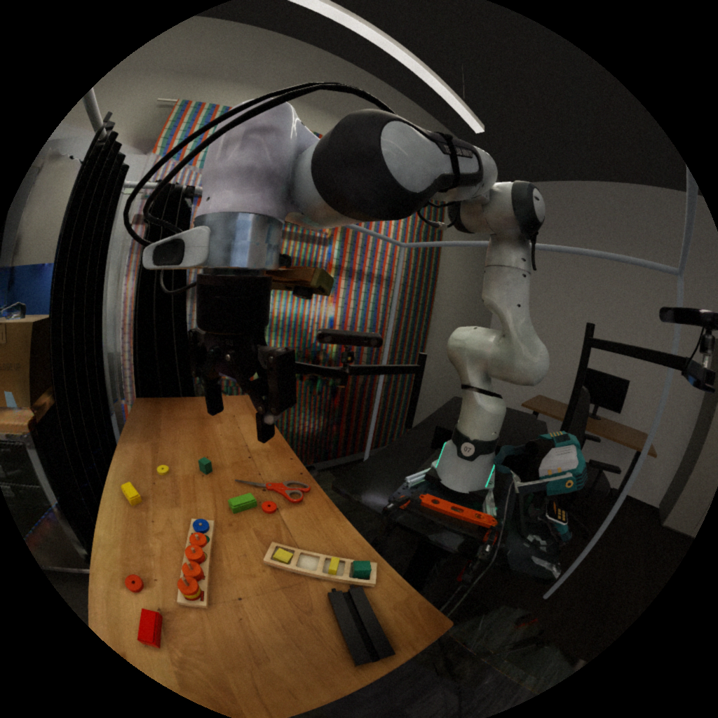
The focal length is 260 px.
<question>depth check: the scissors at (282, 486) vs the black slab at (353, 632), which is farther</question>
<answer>scissors</answer>
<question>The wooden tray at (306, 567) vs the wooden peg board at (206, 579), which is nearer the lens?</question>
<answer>wooden peg board</answer>
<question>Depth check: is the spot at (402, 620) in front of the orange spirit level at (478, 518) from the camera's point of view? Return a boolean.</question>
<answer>True</answer>
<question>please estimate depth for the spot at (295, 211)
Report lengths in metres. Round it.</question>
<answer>0.22</answer>
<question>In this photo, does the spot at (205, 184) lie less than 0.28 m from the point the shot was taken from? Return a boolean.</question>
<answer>True</answer>
